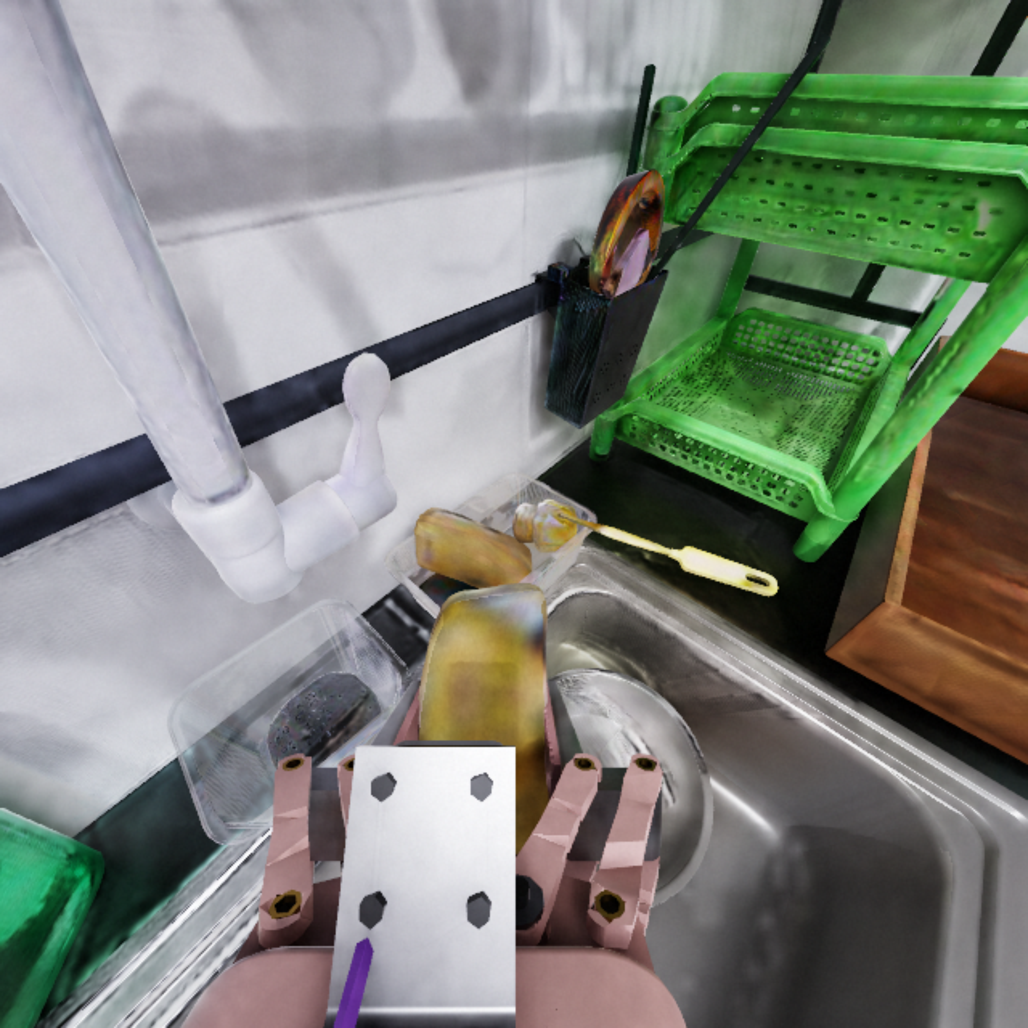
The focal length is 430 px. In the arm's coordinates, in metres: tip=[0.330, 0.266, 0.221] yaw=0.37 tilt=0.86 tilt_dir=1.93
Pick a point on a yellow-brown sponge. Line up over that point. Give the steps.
Yellow-brown sponge: pixel (465, 548)
Going straight down, the gripper lands at: (496, 823)
Error right in the picture ≈ -0.026 m
Error up in the picture ≈ 0.149 m
Picture right, in the arm's axes = (cos(yaw), sin(yaw)) = (cos(0.37), sin(0.37)) = (0.932, 0.362)
Picture up, in the arm's axes = (-sin(yaw), cos(yaw)) = (-0.362, 0.932)
Move = error right · picture right + error up · picture up = -0.026 · (0.932, 0.362) + 0.149 · (-0.362, 0.932) = (-0.078, 0.129) m
Target = tip + move = (0.330, 0.266) + (-0.078, 0.129) = (0.252, 0.395) m
Distance to move = √((-0.078)² + 0.129²) = 0.151 m
Lined up before moving (within 0.02 m)? 0.151 ≥ 0.02, so no
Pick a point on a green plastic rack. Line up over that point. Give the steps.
Green plastic rack: pixel (948, 140)
Going straight down, the gripper lands at: (496, 823)
Error right in the picture ≈ 0.263 m
Error up in the picture ≈ 0.252 m
Picture right, in the arm's axes = (cos(yaw), sin(yaw)) = (cos(0.37), sin(0.37)) = (0.932, 0.362)
Picture up, in the arm's axes = (-sin(yaw), cos(yaw)) = (-0.362, 0.932)
Move = error right · picture right + error up · picture up = 0.263 · (0.932, 0.362) + 0.252 · (-0.362, 0.932) = (0.154, 0.330) m
Target = tip + move = (0.330, 0.266) + (0.154, 0.330) = (0.484, 0.596) m
Distance to move = √(0.154² + 0.330²) = 0.364 m
Lined up before moving (within 0.02 m)? 0.364 ≥ 0.02, so no
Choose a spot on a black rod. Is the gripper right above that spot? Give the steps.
Black rod: pixel (786, 93)
Going straight down, the gripper lands at: (496, 823)
Error right in the picture ≈ 0.177 m
Error up in the picture ≈ 0.291 m
Picture right, in the arm's axes = (cos(yaw), sin(yaw)) = (cos(0.37), sin(0.37)) = (0.932, 0.362)
Picture up, in the arm's axes = (-sin(yaw), cos(yaw)) = (-0.362, 0.932)
Move = error right · picture right + error up · picture up = 0.177 · (0.932, 0.362) + 0.291 · (-0.362, 0.932) = (0.060, 0.335) m
Target = tip + move = (0.330, 0.266) + (0.060, 0.335) = (0.390, 0.601) m
Distance to move = √(0.060² + 0.335²) = 0.340 m
Lined up (within 0.02 m)? 0.340 ≥ 0.02, so no
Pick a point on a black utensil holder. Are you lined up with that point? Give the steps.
Black utensil holder: pixel (604, 334)
Going straight down, the gripper lands at: (496, 823)
Error right in the picture ≈ 0.083 m
Error up in the picture ≈ 0.254 m
Picture right, in the arm's axes = (cos(yaw), sin(yaw)) = (cos(0.37), sin(0.37)) = (0.932, 0.362)
Picture up, in the arm's axes = (-sin(yaw), cos(yaw)) = (-0.362, 0.932)
Move = error right · picture right + error up · picture up = 0.083 · (0.932, 0.362) + 0.254 · (-0.362, 0.932) = (-0.015, 0.267) m
Target = tip + move = (0.330, 0.266) + (-0.015, 0.267) = (0.315, 0.533) m
Distance to move = √((-0.015)² + 0.267²) = 0.267 m
Lined up (within 0.02 m)? 0.267 ≥ 0.02, so no
